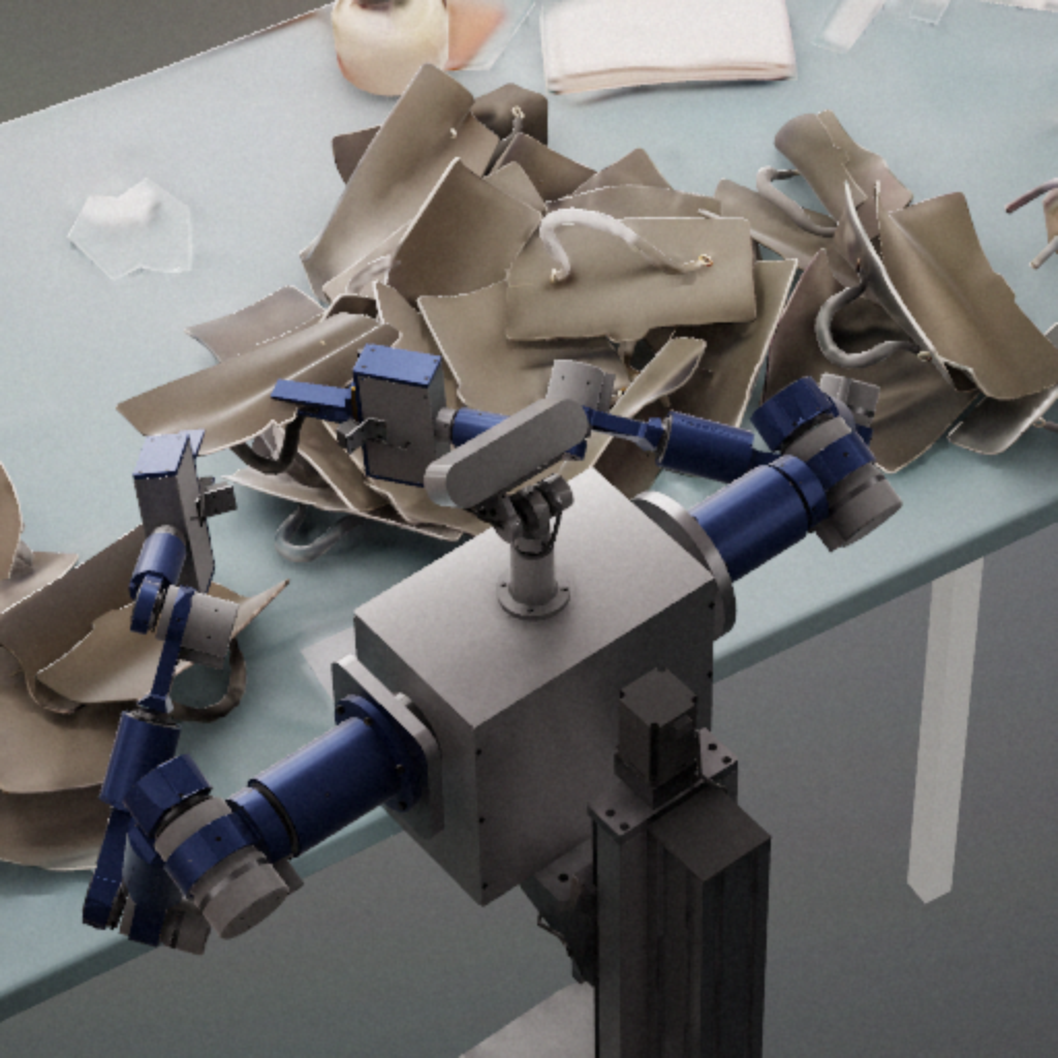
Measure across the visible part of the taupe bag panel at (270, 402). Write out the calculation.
Physical span ≈ 13.0 cm
Endpoints: (250, 351), (294, 460)
Span in the image = √((294 − 250)² + (460 − 351)²) = 118 px
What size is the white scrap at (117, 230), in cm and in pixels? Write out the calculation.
Physical span ≈ 14.7 cm
Endpoints: (68, 237), (189, 221)
Span in the image = √((189 − 68)² + (237 − 221)²) = 122 px
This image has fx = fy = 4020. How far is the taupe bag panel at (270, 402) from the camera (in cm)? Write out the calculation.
Depth = focal length × physical span / span in the image = 4020 × 13.0 / 118 = 442.9 cm
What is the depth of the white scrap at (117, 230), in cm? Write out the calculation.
Depth = focal length × physical span / span in the image = 4020 × 14.7 / 122 = 484.4 cm
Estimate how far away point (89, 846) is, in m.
4.227
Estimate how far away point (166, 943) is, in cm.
385.8
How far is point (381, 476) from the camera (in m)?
4.230
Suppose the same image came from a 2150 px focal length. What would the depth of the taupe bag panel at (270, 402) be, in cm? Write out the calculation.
Depth = focal length × physical span / span in the image = 2150 × 13.0 / 118 = 236.9 cm
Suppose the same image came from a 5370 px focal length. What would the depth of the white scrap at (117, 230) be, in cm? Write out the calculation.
Depth = focal length × physical span / span in the image = 5370 × 14.7 / 122 = 647.0 cm
